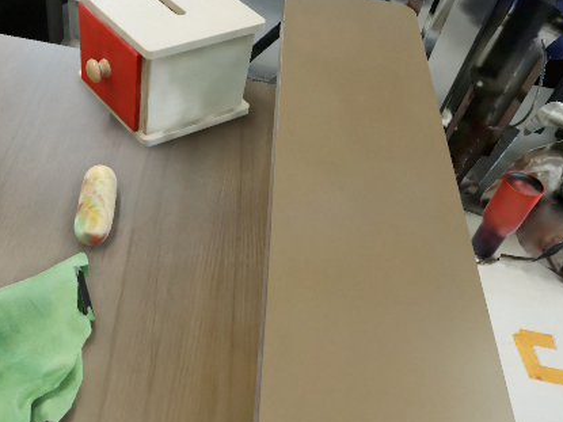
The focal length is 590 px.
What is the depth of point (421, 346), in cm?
36.1
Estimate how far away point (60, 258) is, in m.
0.531
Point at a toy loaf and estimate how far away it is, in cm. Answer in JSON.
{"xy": [99, 204], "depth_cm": 54.7}
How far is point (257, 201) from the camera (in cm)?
61.5
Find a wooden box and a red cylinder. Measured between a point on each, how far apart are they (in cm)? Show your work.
Wooden box: at (155, 45), depth ≈ 56.5 cm
Red cylinder: at (494, 221), depth ≈ 156.5 cm
Difference across the image ≈ 79.9 cm
Depth difference = 156.5 - 56.5 = 100.0 cm
Total distance = √(difference across the image² + depth difference²) = √(79.9² + 100.0²) = 128.0 cm
